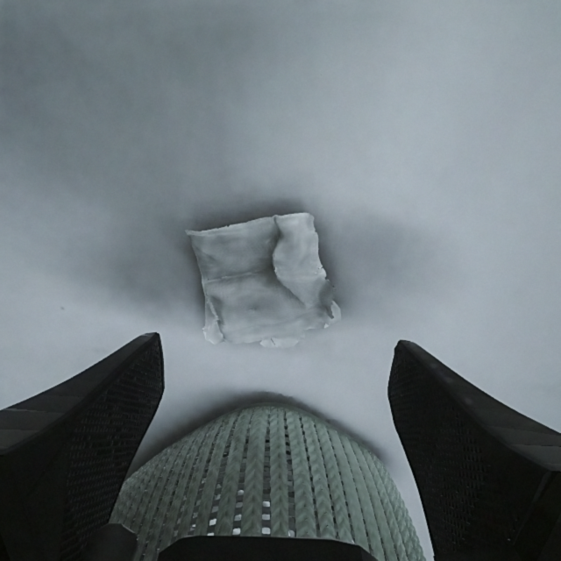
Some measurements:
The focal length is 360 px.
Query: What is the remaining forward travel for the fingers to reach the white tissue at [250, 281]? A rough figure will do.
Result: 1 inch
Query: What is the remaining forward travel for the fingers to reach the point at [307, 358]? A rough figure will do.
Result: 2 inches
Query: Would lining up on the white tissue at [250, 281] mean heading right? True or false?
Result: false
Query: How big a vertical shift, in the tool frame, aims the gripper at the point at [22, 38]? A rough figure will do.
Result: up by 4 inches
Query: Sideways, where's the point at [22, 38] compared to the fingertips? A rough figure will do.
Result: left by 3 inches
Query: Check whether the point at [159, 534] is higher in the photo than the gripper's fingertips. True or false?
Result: false
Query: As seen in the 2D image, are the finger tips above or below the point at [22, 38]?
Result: below
